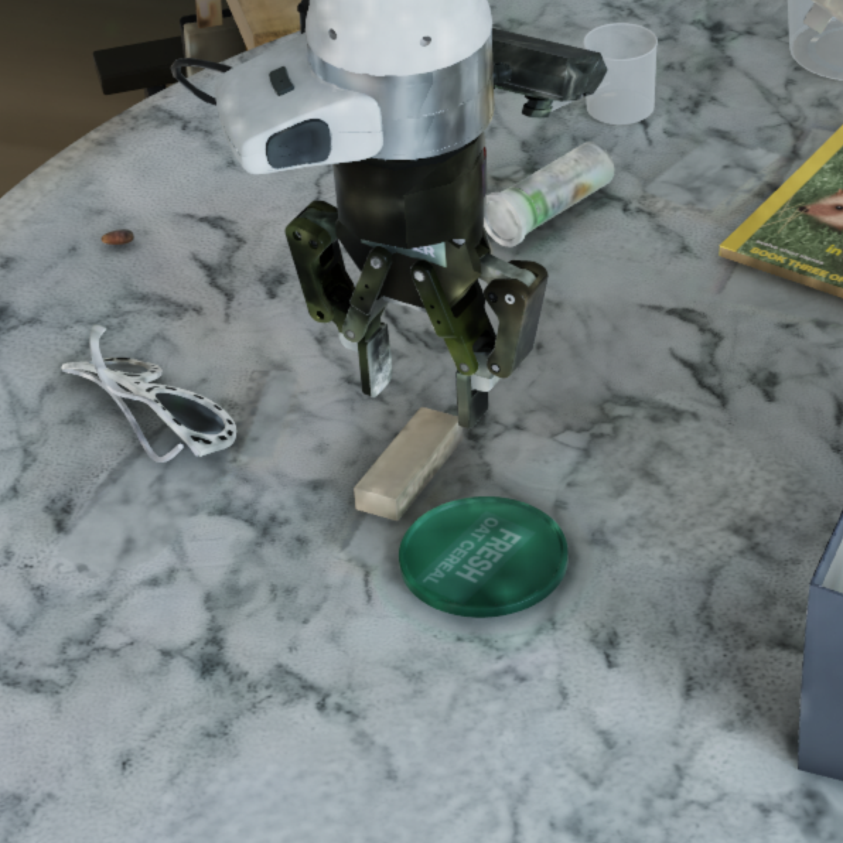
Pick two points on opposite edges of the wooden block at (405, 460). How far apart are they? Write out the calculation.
Real span: about 2.8 cm
Opposite edges: (387, 446), (429, 480)
Span in the image = sqrt((429 - 387)^2 + (480 - 446)^2) = 54 px
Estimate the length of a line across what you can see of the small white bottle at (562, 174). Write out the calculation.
Real span: about 2.9 cm
Opposite edges: (554, 159), (578, 200)
Span in the image = sqrt((578 - 554)^2 + (200 - 159)^2) = 48 px
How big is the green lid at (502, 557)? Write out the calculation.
Real span: about 8.5 cm
Opposite edges: (398, 557), (568, 557)
Span in the image = 568 - 398 = 170 px
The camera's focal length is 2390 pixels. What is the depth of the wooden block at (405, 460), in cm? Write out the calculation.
Distance from the camera = focal length * real span / span in the image = 2390 * 2.8 / 54 = 123.9 cm
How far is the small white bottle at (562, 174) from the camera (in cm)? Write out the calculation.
Distance from the camera = focal length * real span / span in the image = 2390 * 2.9 / 48 = 144.4 cm
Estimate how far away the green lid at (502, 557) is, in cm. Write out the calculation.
Distance from the camera = focal length * real span / span in the image = 2390 * 8.5 / 170 = 119.5 cm
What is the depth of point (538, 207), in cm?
141.3
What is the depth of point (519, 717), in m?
1.118
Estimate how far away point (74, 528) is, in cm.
123.8
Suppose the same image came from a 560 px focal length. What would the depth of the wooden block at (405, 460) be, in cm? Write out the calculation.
Distance from the camera = focal length * real span / span in the image = 560 * 2.8 / 54 = 29.0 cm
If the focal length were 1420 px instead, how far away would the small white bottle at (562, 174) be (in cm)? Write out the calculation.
Distance from the camera = focal length * real span / span in the image = 1420 * 2.9 / 48 = 85.8 cm
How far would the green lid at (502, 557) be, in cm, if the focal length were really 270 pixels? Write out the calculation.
Distance from the camera = focal length * real span / span in the image = 270 * 8.5 / 170 = 13.5 cm
